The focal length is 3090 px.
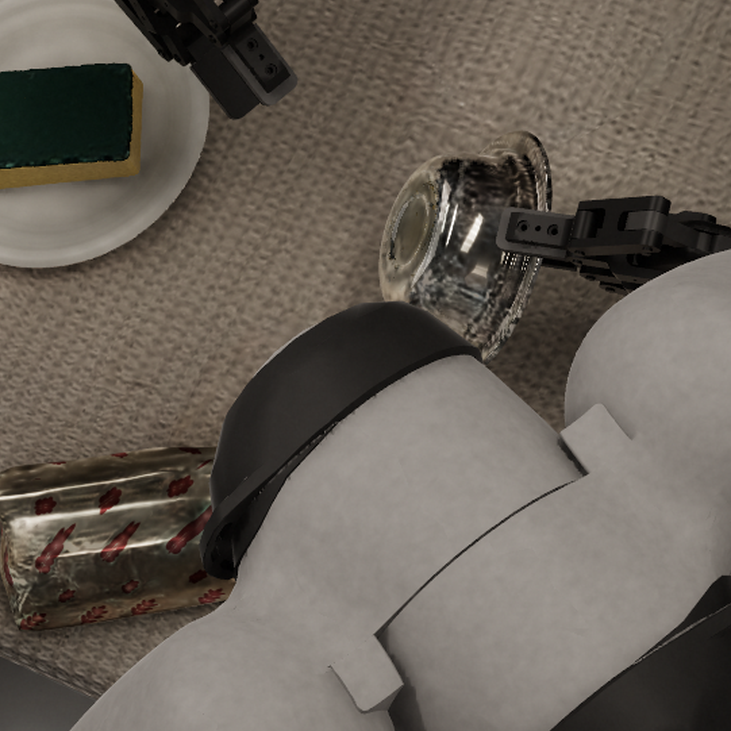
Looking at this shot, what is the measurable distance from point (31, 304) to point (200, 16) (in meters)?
0.247

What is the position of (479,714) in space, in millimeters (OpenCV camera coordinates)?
(37, 115, 1017)

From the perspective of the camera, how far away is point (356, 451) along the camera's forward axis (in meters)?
1.040

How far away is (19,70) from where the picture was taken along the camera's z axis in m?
1.739

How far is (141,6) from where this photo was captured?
1.584m

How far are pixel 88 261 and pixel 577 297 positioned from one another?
0.277 metres

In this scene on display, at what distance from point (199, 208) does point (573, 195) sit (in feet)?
0.687

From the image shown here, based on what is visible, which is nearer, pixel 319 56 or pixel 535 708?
pixel 535 708

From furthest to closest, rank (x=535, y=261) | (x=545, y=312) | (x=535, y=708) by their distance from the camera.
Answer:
(x=545, y=312) > (x=535, y=261) > (x=535, y=708)

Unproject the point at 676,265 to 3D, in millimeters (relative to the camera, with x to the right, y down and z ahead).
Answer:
(148, -48, 1478)

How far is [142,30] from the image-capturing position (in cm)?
162.9

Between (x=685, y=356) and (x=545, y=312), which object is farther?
(x=545, y=312)

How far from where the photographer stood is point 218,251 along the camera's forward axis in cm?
170.3

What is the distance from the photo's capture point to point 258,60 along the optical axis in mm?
1542

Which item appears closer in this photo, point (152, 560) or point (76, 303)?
point (152, 560)

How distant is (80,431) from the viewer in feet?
5.508

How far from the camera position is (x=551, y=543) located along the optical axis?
1.024m

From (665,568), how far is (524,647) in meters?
0.059

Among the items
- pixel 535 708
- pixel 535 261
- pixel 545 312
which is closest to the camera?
pixel 535 708

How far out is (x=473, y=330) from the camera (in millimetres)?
1553

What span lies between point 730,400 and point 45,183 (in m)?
0.763

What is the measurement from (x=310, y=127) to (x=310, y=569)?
709 mm

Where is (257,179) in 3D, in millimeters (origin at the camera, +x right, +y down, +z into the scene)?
(-60, -104, 1715)
